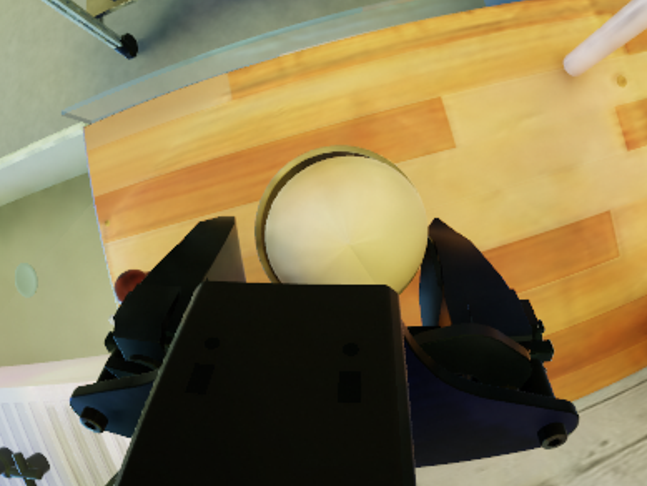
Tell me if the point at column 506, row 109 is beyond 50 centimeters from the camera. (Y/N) N
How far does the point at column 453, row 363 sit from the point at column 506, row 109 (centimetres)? 20.0
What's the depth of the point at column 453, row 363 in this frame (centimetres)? 7.6
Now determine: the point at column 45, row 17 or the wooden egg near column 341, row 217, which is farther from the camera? point at column 45, row 17
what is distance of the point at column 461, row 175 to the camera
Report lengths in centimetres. 23.6
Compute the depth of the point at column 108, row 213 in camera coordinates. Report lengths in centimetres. 26.0
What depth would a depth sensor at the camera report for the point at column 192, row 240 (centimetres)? 11.7
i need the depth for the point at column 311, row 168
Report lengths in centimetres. 10.4
